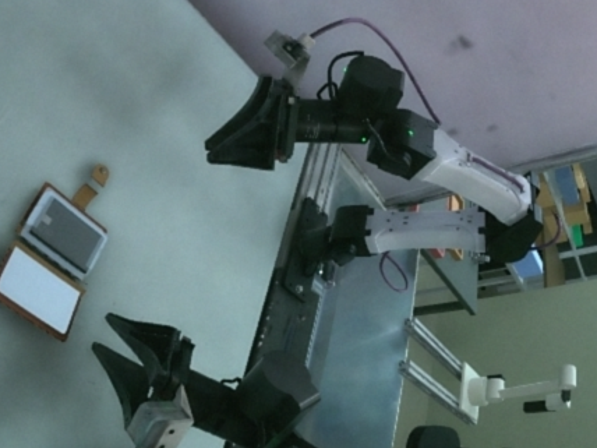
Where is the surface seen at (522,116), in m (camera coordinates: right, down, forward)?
(0.454, -0.217, 0.955)

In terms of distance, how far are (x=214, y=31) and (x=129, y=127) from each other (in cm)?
29.5

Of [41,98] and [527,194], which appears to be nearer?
[41,98]

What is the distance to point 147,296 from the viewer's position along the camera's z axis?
654mm

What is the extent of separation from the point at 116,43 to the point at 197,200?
267 mm

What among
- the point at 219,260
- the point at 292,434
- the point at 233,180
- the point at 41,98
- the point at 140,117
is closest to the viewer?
the point at 292,434

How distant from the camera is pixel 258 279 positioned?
83.6 cm

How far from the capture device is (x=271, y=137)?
0.612 m

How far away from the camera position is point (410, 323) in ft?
3.896

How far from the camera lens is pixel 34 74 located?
0.572 m

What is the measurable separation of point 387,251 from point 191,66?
0.458 m

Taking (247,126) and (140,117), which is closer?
(247,126)

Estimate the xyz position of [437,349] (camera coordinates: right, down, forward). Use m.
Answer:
(0.357, 0.323, 1.258)

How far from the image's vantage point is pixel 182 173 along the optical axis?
0.748m

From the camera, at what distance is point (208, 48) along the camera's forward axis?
2.787 ft

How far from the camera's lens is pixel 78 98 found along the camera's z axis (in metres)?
0.623

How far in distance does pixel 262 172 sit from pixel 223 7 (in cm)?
32.6

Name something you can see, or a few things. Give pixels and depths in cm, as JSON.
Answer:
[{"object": "card holder", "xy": [14, 289], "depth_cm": 47.7}]
